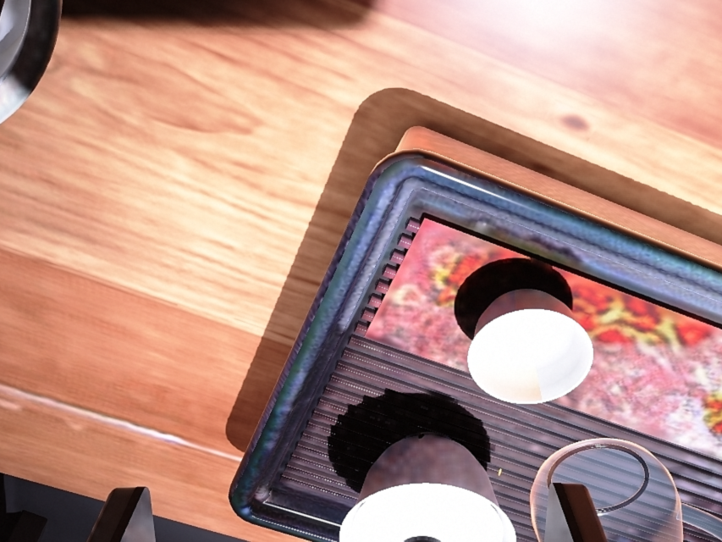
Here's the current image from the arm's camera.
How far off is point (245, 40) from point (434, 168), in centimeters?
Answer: It comes to 11.1 cm.
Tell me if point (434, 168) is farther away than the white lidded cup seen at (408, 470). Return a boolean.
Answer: False
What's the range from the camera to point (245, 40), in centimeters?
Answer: Close to 37.4 cm.
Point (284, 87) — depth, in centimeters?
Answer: 38.6 cm or so.
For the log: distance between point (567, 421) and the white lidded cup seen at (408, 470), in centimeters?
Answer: Close to 9.9 cm.
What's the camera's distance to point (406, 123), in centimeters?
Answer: About 39.1 cm from the camera.
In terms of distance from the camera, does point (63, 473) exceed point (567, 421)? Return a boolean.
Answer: True
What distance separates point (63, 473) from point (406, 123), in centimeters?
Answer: Roughly 34.9 cm.
